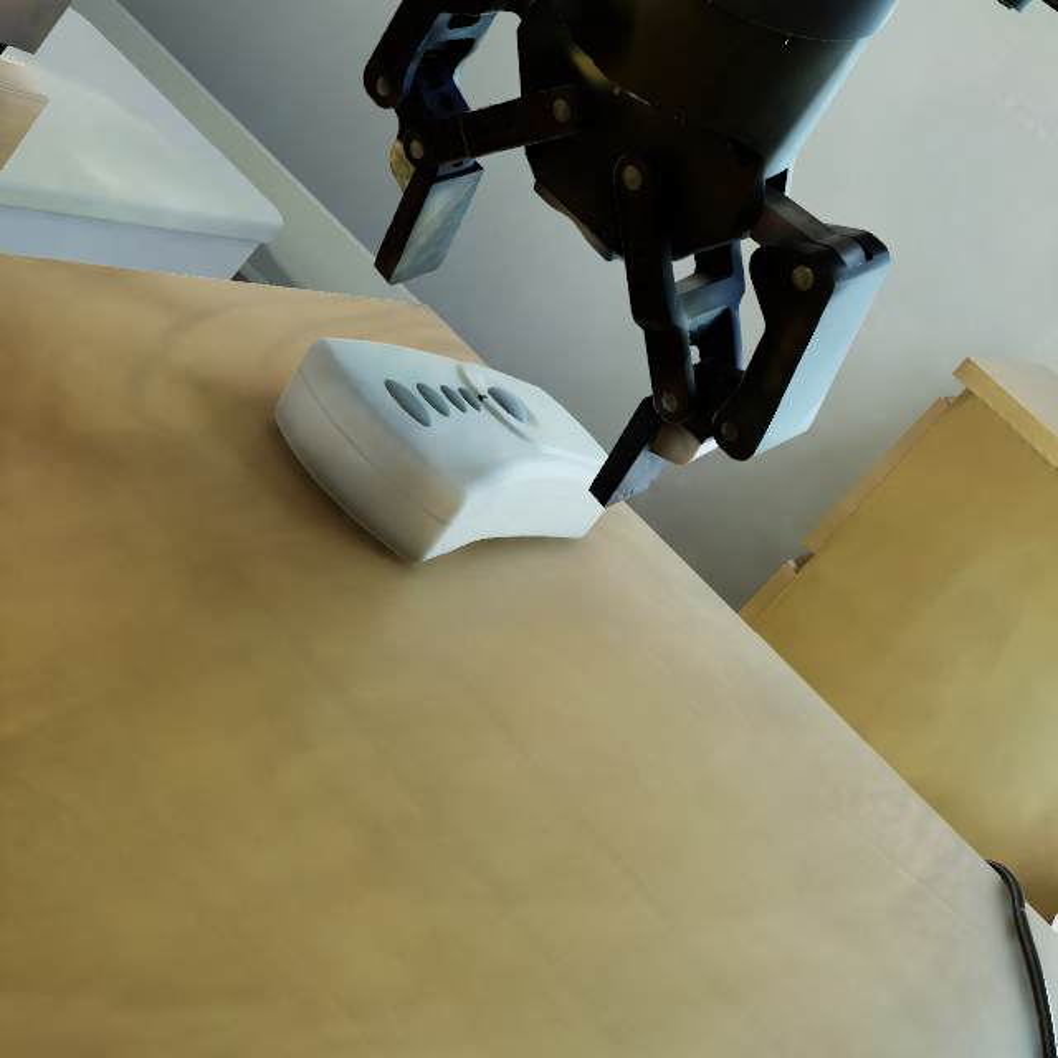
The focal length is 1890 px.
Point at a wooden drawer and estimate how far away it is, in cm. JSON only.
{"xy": [832, 519], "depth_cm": 188.0}
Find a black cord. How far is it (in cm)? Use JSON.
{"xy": [1045, 1004], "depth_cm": 54.0}
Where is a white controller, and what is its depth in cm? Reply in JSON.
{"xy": [386, 448], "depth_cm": 47.7}
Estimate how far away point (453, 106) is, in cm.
51.3
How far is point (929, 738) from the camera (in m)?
1.86
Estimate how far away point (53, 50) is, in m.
2.07
